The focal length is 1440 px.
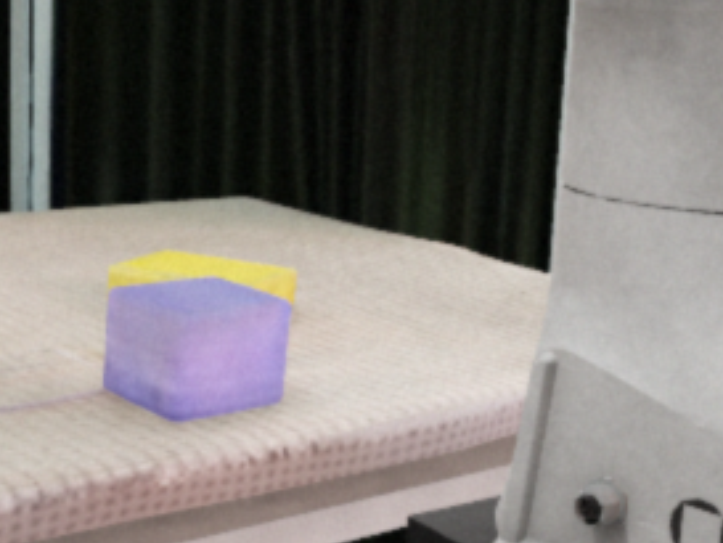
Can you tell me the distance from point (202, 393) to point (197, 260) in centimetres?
24.3

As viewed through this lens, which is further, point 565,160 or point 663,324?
point 565,160

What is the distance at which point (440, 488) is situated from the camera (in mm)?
863

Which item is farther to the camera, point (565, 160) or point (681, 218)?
point (565, 160)

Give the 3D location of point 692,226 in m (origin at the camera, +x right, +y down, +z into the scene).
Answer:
(0.112, -0.015, 0.490)

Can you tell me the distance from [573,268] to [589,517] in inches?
3.56

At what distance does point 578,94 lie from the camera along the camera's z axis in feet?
1.707

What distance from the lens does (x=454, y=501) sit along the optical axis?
0.872 metres

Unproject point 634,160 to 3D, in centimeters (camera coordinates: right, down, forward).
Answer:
(9.4, -3.8, 49.7)

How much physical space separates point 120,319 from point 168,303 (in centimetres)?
3.4

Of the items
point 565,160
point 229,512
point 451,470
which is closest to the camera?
point 565,160

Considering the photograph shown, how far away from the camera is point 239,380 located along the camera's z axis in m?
0.715

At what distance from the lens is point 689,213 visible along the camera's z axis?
49.0 centimetres

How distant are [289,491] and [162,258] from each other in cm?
26.3

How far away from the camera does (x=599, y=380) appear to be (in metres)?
0.502

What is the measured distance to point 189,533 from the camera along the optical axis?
0.686 meters

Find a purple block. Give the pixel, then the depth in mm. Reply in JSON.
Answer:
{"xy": [170, 374], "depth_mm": 693}

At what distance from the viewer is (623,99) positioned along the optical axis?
1.633 ft
